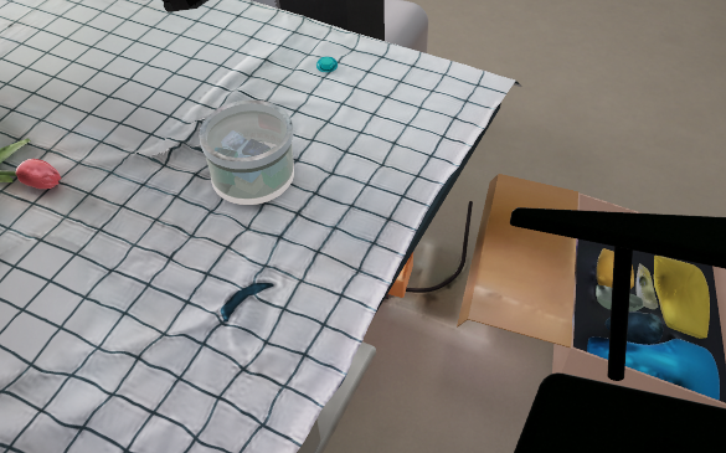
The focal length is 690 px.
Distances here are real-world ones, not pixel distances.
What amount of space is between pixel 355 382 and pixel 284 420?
0.815 metres

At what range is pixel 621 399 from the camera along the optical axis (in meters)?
0.915

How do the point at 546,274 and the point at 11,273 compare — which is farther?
the point at 546,274

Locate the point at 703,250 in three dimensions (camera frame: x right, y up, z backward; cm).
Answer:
(42.9, -3.0, -84.6)

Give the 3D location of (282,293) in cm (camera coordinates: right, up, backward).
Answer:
(-8.2, -6.9, -71.4)

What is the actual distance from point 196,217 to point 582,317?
889mm

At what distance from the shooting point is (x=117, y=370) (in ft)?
2.181

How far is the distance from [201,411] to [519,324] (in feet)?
2.601

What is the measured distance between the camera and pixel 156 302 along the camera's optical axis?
0.714m

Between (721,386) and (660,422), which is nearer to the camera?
(660,422)

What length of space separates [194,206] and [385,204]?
0.217 meters

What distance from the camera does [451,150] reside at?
84.2cm

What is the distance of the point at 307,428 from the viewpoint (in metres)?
0.618

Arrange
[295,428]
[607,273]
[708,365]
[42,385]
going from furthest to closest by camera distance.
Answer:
[607,273] > [708,365] > [42,385] > [295,428]

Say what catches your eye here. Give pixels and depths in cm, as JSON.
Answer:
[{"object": "clear plastic jar", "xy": [277, 176], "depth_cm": 78.1}, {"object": "pink tulip flower", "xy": [40, 175], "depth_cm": 80.1}, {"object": "yellow bag", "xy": [678, 278], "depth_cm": 136.3}]

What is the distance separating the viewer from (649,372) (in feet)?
4.037

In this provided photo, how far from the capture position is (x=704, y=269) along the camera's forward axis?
144.2cm

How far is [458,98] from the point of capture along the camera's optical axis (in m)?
0.906
